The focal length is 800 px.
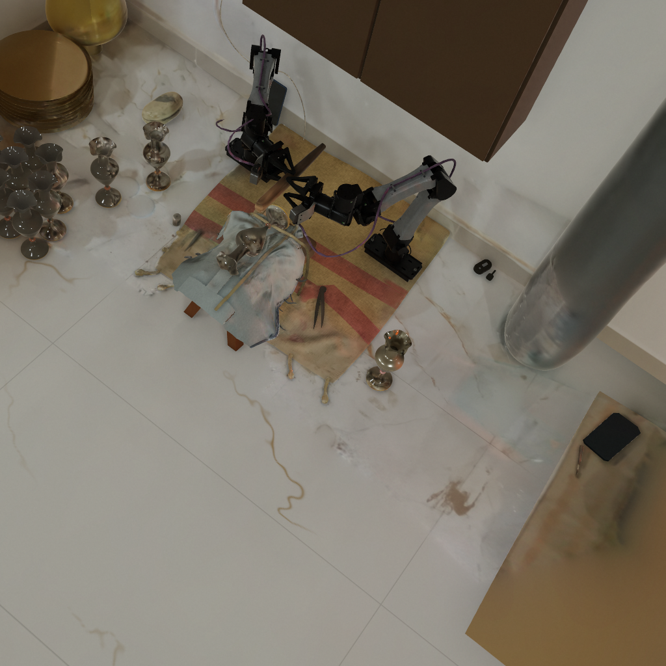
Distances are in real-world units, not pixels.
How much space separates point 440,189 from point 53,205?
1.153m

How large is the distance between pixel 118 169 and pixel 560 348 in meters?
1.476

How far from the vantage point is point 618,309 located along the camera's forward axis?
2.244 m

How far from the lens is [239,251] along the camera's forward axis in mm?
2245

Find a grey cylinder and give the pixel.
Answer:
(598, 286)

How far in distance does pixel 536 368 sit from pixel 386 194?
0.773 metres

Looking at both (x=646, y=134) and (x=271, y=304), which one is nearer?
(x=646, y=134)

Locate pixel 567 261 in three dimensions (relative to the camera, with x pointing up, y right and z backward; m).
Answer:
(0.196, 0.640, -2.174)

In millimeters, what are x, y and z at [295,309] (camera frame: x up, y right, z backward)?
(76, -119, -2538)

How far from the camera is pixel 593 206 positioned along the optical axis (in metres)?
2.040

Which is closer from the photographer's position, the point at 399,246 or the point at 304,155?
the point at 399,246

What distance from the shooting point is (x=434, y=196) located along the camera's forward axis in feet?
7.725

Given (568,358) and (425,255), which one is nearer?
(568,358)

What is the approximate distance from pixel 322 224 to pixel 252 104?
51.3 cm

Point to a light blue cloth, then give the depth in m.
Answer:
[255,324], 2.277 m

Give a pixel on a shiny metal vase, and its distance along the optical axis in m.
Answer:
(397,350), 2.308 m

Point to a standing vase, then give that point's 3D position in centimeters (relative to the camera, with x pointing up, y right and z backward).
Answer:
[154,149], at (58.4, -56.8, -253.3)

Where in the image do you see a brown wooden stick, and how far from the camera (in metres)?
(270, 196), 2.230 metres

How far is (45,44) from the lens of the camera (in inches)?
106.47

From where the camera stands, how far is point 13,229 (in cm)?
248.6

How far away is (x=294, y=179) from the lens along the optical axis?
225.2 cm

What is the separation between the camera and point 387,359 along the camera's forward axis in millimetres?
2315
